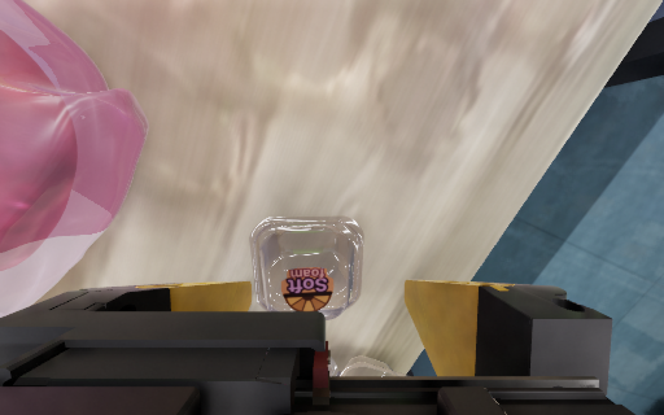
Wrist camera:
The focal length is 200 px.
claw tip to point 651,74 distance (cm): 43.8
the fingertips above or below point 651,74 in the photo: below
